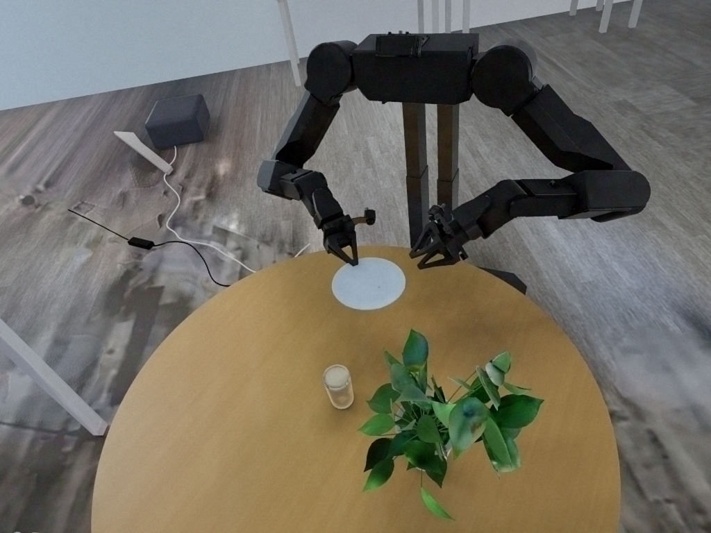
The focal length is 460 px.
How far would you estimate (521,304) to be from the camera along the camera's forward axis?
1.100 metres

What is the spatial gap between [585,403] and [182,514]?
0.790 meters

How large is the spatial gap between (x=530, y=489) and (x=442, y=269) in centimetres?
57.0

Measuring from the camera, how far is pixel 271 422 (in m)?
0.958

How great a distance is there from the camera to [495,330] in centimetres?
105.4

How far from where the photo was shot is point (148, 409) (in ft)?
3.347

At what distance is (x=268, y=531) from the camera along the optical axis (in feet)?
2.639

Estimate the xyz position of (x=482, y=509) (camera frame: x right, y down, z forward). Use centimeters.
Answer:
(21.7, 41.4, 78.5)

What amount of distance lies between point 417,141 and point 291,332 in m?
0.618

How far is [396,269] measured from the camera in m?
1.012

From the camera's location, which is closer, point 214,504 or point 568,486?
point 568,486

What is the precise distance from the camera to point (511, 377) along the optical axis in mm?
961

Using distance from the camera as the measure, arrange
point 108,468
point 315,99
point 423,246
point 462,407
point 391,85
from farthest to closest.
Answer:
point 423,246 → point 315,99 → point 391,85 → point 108,468 → point 462,407

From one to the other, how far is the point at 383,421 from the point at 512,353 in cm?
40.7

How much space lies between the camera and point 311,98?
3.767ft

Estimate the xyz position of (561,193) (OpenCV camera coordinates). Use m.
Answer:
(0.419, -0.148, 0.940)

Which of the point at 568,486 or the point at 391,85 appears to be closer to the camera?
the point at 568,486

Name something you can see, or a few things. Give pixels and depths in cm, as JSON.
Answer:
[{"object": "green plant", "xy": [443, 428], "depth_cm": 74.7}, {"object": "white dish", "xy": [362, 286], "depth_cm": 100.1}]
